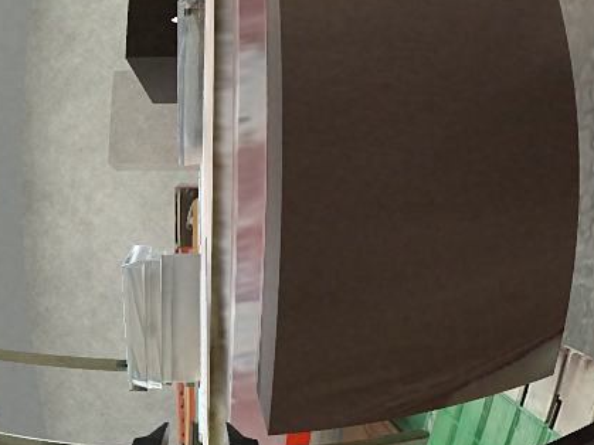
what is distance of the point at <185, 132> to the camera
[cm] 45.9 centimetres
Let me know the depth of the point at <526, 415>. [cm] 66.6 centimetres
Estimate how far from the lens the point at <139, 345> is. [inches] 19.7 inches
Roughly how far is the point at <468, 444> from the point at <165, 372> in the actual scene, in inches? 29.8 inches
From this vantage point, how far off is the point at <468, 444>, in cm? 82.5 centimetres
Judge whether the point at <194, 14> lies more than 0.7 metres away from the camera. no
